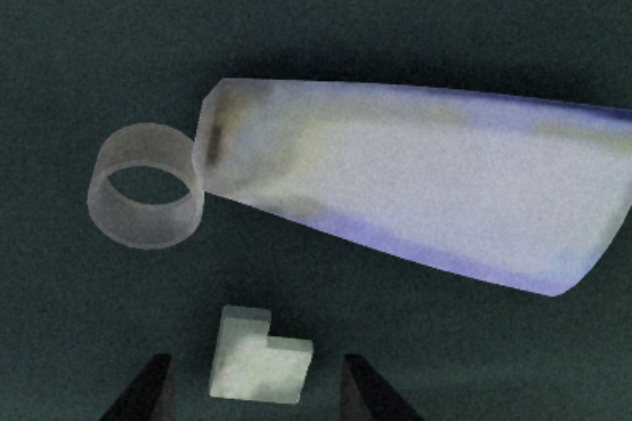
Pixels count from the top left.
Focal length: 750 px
Counting only the direction the gripper points, pixel (x=43, y=356) is ahead of the jaw tips by 0.007 m.
In the camera picture, the vertical way to aim at pixel (x=198, y=413) is down.
Measured left/right from the fingertips, pixel (x=43, y=356) sits 0.039 m left.
The left/right displacement of pixel (x=184, y=409) relative to the tool tip is 0.014 m left.
